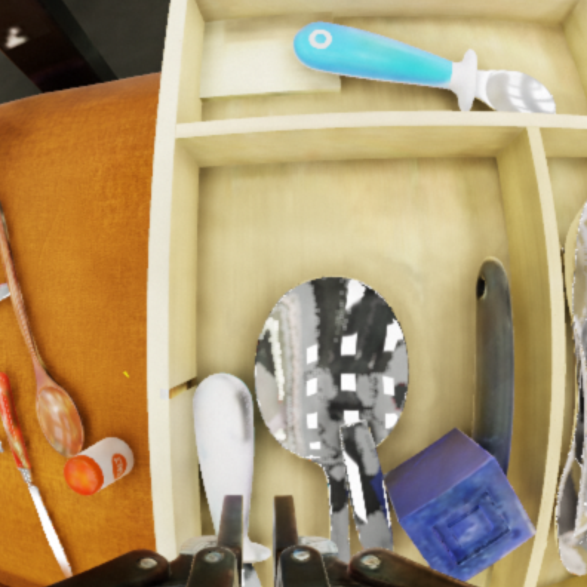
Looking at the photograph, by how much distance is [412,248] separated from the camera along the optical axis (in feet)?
0.575

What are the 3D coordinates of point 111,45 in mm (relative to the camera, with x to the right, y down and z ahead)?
(-437, -588, 824)

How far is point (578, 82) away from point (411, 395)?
0.184 m

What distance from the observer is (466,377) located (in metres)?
0.171

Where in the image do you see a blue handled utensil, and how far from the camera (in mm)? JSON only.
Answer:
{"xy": [313, 51], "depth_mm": 163}

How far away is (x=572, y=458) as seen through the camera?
0.164 m

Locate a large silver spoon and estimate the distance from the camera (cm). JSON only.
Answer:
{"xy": [331, 355], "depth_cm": 17.2}

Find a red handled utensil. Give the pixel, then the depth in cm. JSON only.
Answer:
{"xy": [6, 412], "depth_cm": 29.1}

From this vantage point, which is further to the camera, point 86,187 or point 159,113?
point 86,187

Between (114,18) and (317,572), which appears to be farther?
(114,18)

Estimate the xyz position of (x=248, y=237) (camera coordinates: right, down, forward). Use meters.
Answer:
(-0.019, -0.024, 0.180)

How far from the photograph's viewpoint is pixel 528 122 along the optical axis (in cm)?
14.0

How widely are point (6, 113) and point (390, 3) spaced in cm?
41.6

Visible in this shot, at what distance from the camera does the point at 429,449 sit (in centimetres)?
16.6

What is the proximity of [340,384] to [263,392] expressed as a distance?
1.29 inches

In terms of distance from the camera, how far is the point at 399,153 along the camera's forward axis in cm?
17.2

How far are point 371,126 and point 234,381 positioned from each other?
0.111 m

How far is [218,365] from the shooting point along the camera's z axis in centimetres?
17.8

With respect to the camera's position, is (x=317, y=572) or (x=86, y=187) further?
(x=86, y=187)

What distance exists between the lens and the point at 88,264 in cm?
30.6
